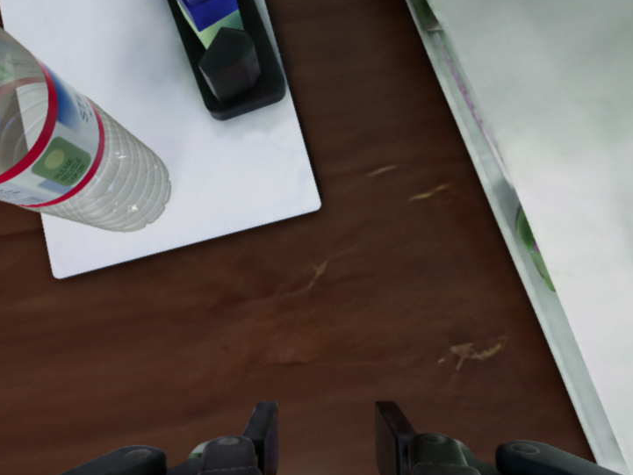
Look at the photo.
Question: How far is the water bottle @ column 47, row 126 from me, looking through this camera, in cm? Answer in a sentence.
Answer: The range from the camera to the water bottle @ column 47, row 126 is 14.7 centimeters.

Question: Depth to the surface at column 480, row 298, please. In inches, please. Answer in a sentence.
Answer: From the lens, the surface at column 480, row 298 is about 11.1 inches away.

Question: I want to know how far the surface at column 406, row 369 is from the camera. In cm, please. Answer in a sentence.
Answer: The distance from the camera to the surface at column 406, row 369 is 27.5 centimeters.

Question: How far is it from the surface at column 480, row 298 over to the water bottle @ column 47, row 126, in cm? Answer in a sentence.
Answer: The straight-line distance between the surface at column 480, row 298 and the water bottle @ column 47, row 126 is 27.7 centimeters.

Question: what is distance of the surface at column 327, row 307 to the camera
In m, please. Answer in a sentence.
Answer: The z-distance from the camera to the surface at column 327, row 307 is 0.279 meters.

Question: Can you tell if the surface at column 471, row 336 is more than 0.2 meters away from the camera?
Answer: yes

